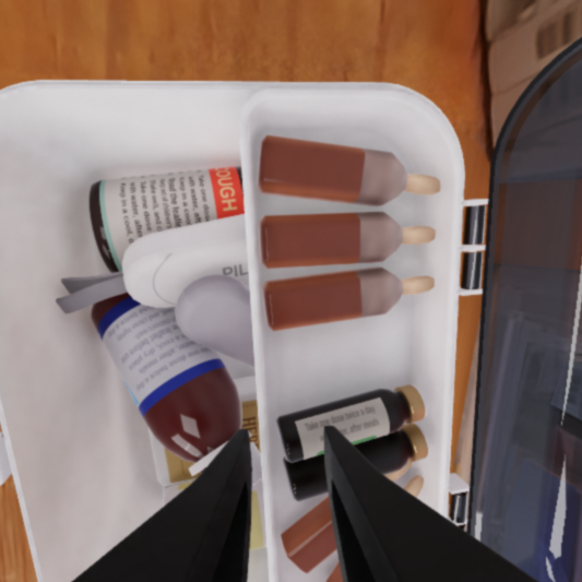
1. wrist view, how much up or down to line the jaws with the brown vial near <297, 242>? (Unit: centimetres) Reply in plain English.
The brown vial near <297, 242> is 5.5 cm up.
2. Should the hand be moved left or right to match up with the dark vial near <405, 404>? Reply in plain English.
It's right for the dark vial near <405, 404>.
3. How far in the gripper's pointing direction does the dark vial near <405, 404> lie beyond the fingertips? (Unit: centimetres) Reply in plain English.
Looks like 2.9 cm.
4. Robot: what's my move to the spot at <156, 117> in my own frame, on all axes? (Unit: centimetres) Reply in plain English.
It needs 4.3 cm left, 9.3 cm up and 4.7 cm forward.
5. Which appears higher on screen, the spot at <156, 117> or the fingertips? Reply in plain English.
The spot at <156, 117> is higher in the photo.
